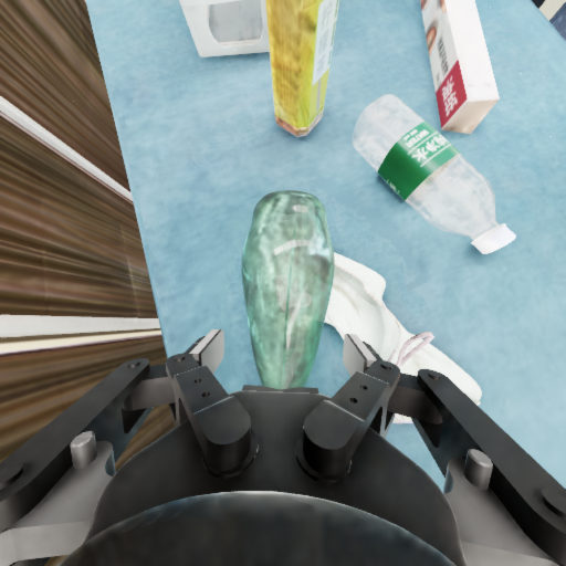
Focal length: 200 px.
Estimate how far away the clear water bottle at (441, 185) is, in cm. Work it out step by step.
True span ≈ 20.7 cm
Opposite edges: (363, 109), (491, 234)
Span in pixels = sqrt((491 - 363)^2 + (234 - 109)^2) = 179 px
Distance from the camera = focal length * true span / span in pixels = 200 * 20.7 / 179 = 23.1 cm
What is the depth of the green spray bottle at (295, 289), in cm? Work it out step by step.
True span ≈ 8.3 cm
Opposite edges: (243, 289), (331, 289)
Span in pixels = 331 - 243 = 88 px
Distance from the camera = focal length * true span / span in pixels = 200 * 8.3 / 88 = 18.9 cm
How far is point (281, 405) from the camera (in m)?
0.07
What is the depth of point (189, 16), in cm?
29.8
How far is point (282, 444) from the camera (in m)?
0.06
